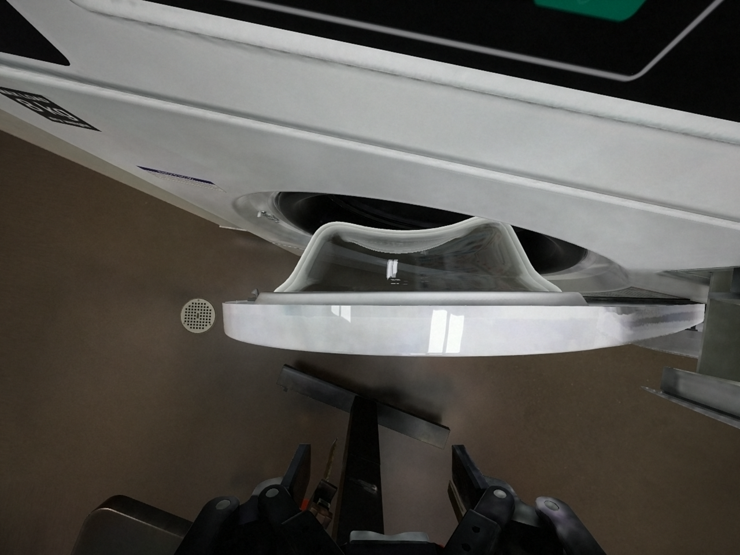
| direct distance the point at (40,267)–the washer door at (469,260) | 154 cm. |
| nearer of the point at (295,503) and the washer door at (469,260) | The point at (295,503). |
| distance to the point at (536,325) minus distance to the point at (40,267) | -80 cm. |
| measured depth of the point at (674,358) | 99 cm. |
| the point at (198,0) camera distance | 8 cm. |
